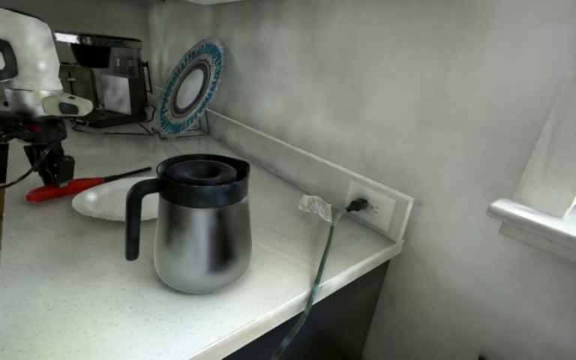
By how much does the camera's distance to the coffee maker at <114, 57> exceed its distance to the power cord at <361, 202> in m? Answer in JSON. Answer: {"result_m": 0.557}
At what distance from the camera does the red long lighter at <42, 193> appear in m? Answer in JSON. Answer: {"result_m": 0.610}
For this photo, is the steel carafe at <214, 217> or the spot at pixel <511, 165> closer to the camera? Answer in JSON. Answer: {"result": "steel carafe at <214, 217>"}
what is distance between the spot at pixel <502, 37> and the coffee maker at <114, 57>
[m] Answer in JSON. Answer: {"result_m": 1.322}
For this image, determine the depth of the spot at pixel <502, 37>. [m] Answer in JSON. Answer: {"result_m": 0.462}
